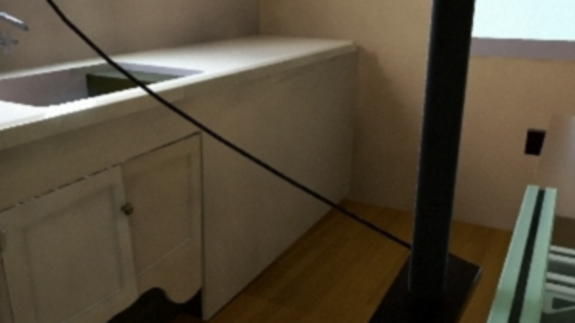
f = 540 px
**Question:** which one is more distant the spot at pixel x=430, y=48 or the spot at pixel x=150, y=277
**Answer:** the spot at pixel x=150, y=277

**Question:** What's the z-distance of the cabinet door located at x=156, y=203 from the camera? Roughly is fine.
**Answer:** 163 centimetres

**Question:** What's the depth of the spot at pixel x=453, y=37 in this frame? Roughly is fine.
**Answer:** 44 centimetres

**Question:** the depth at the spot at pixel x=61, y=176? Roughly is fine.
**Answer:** 126 centimetres

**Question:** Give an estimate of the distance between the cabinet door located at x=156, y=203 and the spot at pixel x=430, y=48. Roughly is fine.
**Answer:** 130 centimetres

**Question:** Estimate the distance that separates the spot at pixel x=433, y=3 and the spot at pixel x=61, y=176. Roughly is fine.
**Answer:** 106 centimetres

